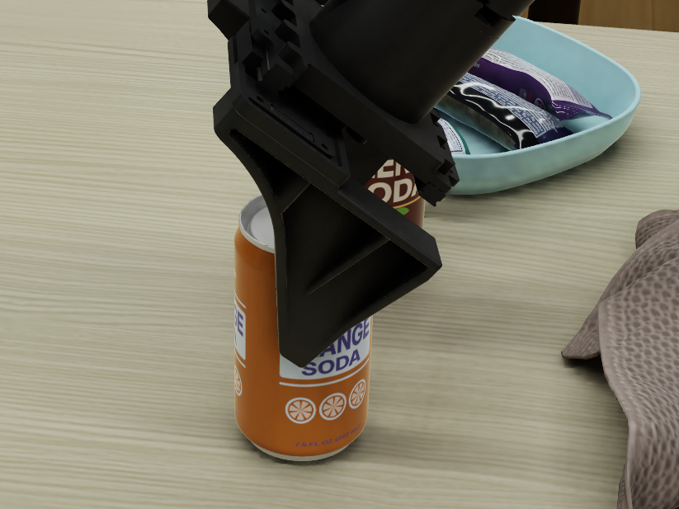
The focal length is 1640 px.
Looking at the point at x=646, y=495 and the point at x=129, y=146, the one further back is the point at x=129, y=146.
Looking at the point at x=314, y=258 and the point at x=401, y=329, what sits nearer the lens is the point at x=314, y=258.
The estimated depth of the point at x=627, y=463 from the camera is 621 mm.
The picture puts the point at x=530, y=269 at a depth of 831 mm.
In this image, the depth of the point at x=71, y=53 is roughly 1037 mm.
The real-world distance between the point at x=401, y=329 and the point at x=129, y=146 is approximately 233 mm.
